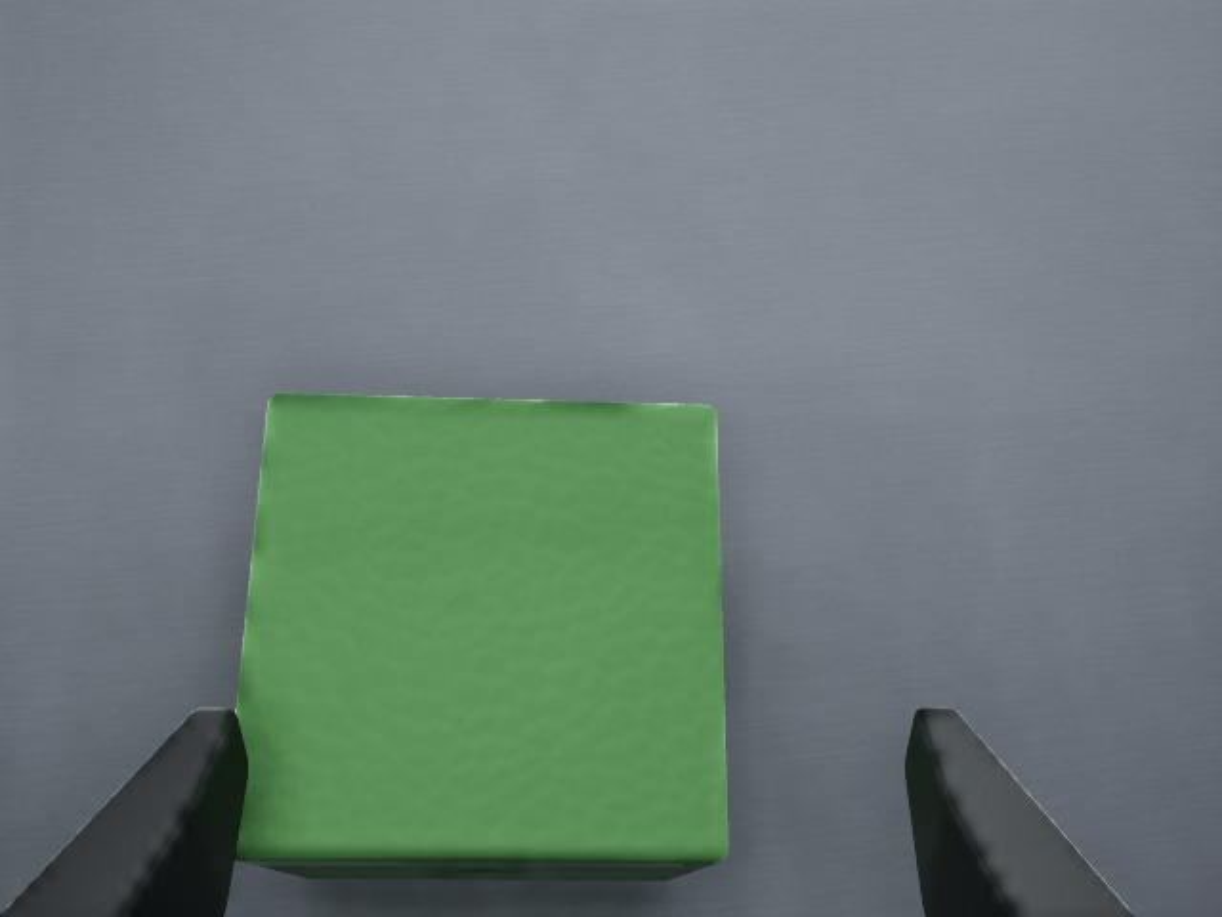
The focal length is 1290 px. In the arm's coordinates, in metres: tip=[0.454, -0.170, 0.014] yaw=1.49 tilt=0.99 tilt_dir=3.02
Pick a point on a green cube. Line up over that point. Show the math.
Green cube: at (445, 585)
Going straight down, the gripper lands at: (570, 760)
Error right in the picture: about -0.016 m
Error up in the picture: about 0.023 m
Picture right, in the arm's axes = (cos(yaw), sin(yaw)) = (cos(1.49), sin(1.49)) = (0.081, 0.997)
Picture up, in the arm's axes = (-sin(yaw), cos(yaw)) = (-0.997, 0.081)
Move = error right * picture right + error up * picture up = -0.016 * (0.081, 0.997) + 0.023 * (-0.997, 0.081) = (-0.024, -0.014) m
New position = tip + move = (0.454, -0.170) + (-0.024, -0.014) = (0.430, -0.184) m
Length of the move = sqrt((-0.024)^2 + (-0.014)^2) = 0.028 m
Lined up before moving (within 0.02 m)? 0.028 >= 0.02, so no
